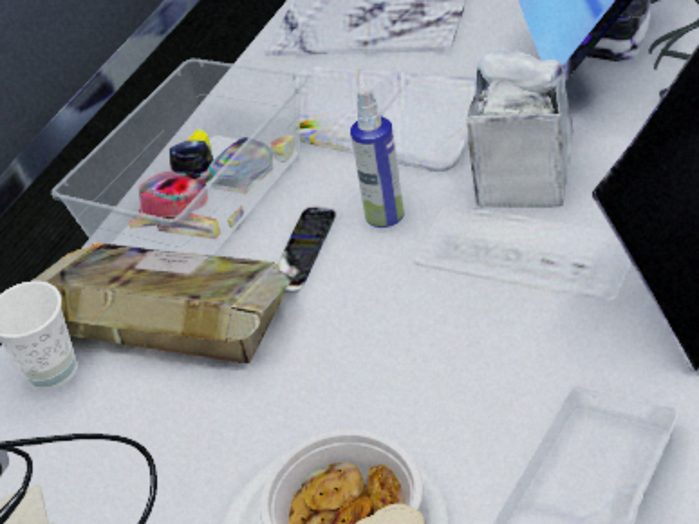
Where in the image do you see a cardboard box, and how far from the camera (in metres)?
(188, 288), 1.271 metres

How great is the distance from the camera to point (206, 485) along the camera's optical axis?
114.4 cm

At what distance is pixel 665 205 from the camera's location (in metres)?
1.157

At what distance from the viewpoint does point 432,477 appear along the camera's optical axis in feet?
3.639

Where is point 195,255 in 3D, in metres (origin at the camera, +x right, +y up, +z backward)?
(-0.188, 0.007, -1.357)

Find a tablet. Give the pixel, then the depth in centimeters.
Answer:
(609, 22), 140.9 centimeters

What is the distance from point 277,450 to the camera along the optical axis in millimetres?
1166

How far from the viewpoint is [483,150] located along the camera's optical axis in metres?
1.361

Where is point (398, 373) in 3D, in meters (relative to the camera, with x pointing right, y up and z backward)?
(0.053, -0.123, -1.225)

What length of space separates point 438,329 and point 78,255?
18.16 inches

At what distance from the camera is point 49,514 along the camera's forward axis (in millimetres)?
1145

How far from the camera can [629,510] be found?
100.3 cm

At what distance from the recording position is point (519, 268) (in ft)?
4.345

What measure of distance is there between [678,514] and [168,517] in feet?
1.631

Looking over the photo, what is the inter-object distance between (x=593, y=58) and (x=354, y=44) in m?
0.365
